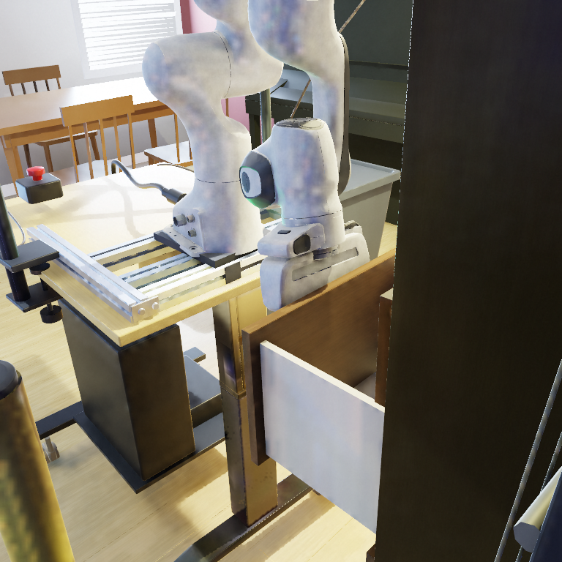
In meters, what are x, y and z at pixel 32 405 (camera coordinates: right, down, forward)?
(-0.919, 0.459, 2.101)

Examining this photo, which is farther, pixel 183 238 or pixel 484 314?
pixel 183 238

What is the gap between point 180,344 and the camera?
4.747 feet

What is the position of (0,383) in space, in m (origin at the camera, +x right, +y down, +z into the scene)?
(-0.262, 0.095, 0.531)

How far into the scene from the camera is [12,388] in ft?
1.757

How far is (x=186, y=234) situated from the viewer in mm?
1140

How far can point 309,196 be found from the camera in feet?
2.528

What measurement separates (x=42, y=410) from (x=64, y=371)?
0.774ft

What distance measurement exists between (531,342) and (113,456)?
143.8 centimetres

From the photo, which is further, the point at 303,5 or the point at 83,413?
the point at 83,413

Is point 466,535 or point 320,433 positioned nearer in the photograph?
point 466,535

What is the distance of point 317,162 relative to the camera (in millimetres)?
758

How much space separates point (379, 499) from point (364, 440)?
0.209ft

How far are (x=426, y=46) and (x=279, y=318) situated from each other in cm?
41.3

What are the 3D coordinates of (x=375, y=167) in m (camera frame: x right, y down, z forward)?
(0.450, -0.545, 2.719)

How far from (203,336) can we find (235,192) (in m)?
1.515

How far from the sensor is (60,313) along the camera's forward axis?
1.213 meters

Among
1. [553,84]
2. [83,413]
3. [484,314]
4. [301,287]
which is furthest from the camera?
[83,413]

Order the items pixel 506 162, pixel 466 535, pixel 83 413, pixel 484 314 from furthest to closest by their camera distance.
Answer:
pixel 83 413, pixel 466 535, pixel 484 314, pixel 506 162

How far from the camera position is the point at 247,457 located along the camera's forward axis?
4.285 ft

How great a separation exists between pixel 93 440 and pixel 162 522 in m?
0.314

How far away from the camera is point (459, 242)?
0.434 meters

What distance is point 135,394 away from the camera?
4.610ft
